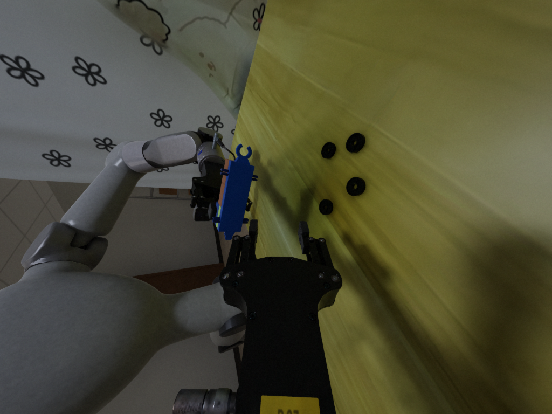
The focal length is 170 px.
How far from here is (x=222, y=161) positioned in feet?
1.130

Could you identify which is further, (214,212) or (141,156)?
(141,156)

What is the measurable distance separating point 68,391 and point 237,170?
1.376 feet

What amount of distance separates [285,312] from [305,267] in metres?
0.037

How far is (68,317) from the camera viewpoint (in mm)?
290

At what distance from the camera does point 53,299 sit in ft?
0.980

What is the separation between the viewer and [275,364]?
0.083 metres

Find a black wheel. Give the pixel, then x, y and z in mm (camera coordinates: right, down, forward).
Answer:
(349, 143), at (108, -93, 245)

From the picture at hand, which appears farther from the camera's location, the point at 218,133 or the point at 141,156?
the point at 141,156

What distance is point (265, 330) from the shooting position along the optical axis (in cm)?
9.4

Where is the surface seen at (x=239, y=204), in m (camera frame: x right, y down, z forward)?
(-0.047, -0.003, 0.218)

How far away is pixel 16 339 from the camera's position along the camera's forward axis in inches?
9.97

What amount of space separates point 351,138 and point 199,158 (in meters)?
0.279

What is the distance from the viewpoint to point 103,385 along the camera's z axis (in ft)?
0.907

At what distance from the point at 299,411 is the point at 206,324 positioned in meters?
0.443

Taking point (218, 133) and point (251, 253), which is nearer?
point (251, 253)

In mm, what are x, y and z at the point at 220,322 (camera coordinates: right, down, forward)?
(-145, 298, 434)

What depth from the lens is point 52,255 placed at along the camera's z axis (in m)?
0.380
